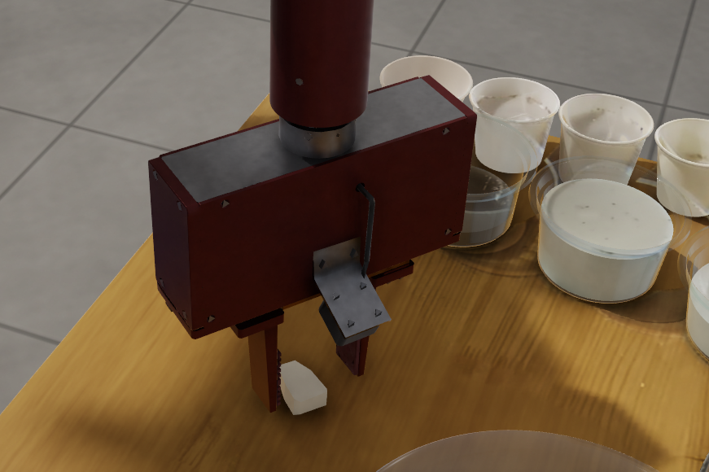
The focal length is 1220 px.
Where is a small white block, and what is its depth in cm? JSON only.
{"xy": [302, 382], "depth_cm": 69.8}
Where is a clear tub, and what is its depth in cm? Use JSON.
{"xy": [611, 254], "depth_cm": 73.1}
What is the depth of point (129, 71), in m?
1.914
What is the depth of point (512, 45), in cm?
198.6
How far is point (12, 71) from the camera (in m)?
1.911
